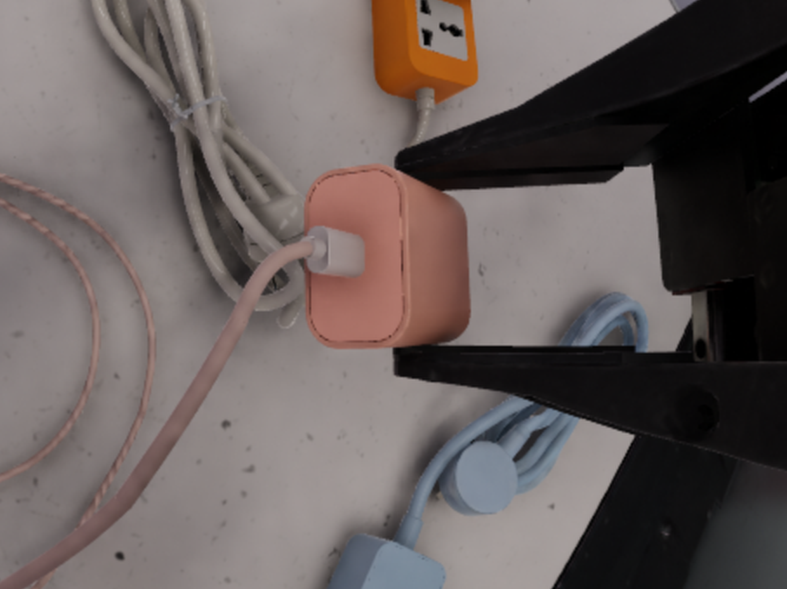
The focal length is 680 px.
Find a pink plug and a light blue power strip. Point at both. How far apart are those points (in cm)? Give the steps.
Pink plug: pixel (374, 299), depth ≈ 15.3 cm
Light blue power strip: pixel (370, 582), depth ≈ 26.7 cm
Gap in the image plane ≈ 14.3 cm
Depth gap = 26.7 − 15.3 = 11.4 cm
Straight-line distance = √(gap in the image plane² + depth gap²) = √(14.3² + 11.4²) = 18.3 cm
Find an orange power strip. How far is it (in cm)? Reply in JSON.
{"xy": [433, 46], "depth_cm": 35.8}
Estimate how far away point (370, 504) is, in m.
0.308
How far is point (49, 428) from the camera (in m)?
0.224
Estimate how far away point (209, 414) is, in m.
0.269
